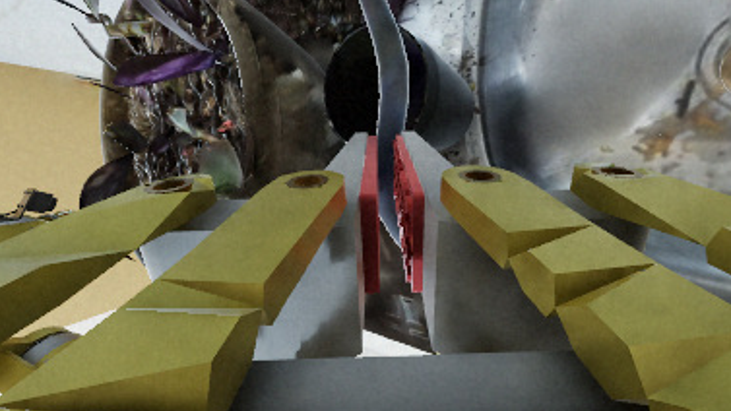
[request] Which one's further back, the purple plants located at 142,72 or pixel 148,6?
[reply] purple plants located at 142,72
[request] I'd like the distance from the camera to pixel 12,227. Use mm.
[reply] 330
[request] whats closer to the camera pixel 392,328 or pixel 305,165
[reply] pixel 305,165
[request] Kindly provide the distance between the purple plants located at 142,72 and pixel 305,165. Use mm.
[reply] 117
